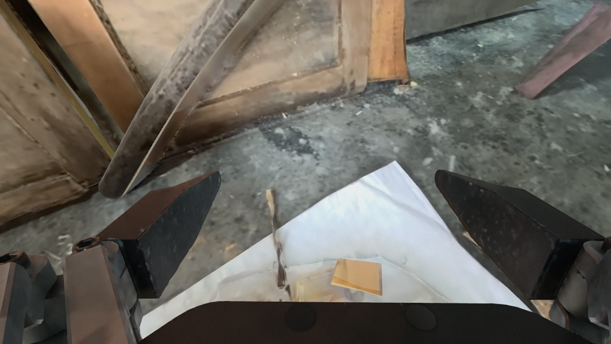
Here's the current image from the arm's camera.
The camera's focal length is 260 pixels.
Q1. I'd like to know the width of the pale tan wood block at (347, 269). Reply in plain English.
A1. I'd put it at 0.030m.

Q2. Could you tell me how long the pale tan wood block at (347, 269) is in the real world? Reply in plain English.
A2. My estimate is 0.049m.

